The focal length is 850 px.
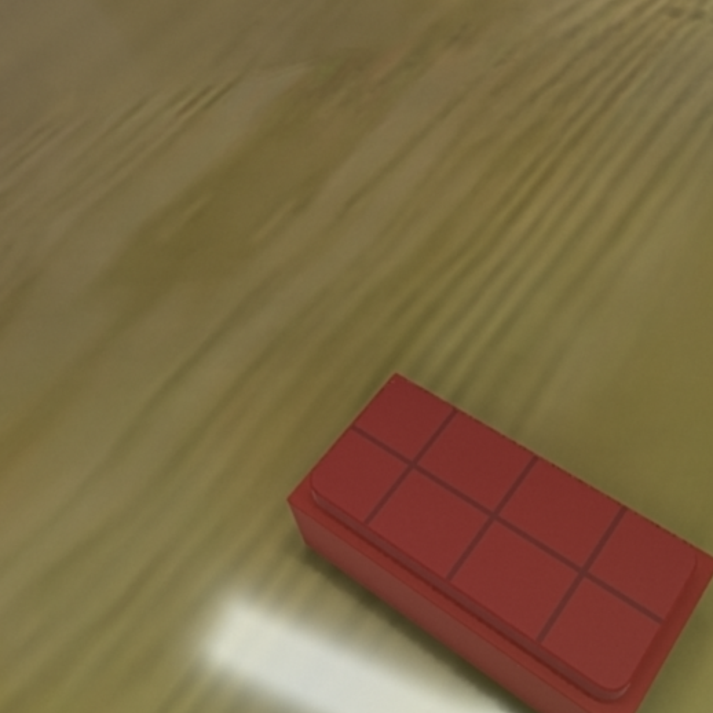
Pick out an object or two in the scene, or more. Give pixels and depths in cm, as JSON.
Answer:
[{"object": "long red brick", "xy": [490, 531], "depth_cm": 13.4}]

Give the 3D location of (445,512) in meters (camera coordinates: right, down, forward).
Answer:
(0.014, 0.025, 0.137)

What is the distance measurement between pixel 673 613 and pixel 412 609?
4.2 cm

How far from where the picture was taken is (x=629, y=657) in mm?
121

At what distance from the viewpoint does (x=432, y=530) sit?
13.5cm

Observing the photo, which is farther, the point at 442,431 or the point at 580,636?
the point at 442,431

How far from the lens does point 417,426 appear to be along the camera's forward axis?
14.6cm

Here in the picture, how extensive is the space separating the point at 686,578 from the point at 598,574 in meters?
0.013

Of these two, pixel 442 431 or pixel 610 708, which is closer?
pixel 610 708

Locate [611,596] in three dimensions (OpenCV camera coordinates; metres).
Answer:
(0.038, 0.036, 0.126)

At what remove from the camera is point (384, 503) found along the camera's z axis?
13.9 centimetres

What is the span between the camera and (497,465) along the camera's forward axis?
5.52 inches

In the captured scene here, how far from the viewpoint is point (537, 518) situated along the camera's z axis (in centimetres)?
13.4

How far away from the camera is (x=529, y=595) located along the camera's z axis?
0.418 feet

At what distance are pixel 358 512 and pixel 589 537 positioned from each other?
37 mm

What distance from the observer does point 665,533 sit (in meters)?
0.131
